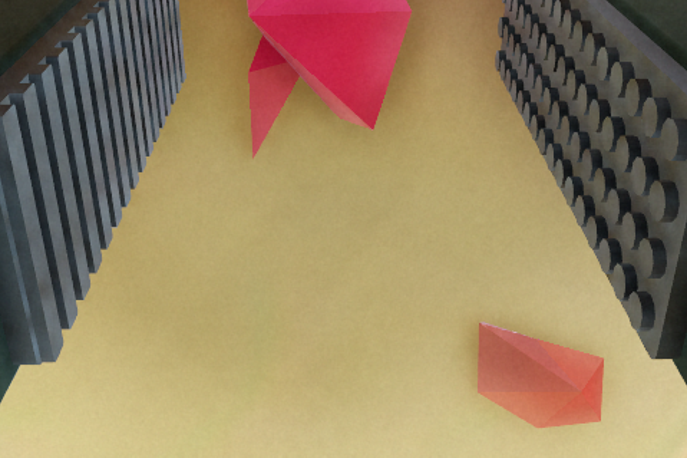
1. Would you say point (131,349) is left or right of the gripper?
left
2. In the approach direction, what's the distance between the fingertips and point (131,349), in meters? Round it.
0.01
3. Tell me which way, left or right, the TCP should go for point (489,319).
right
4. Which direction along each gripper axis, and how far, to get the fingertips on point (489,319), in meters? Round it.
right by 0.03, down by 0.07 and forward by 0.01
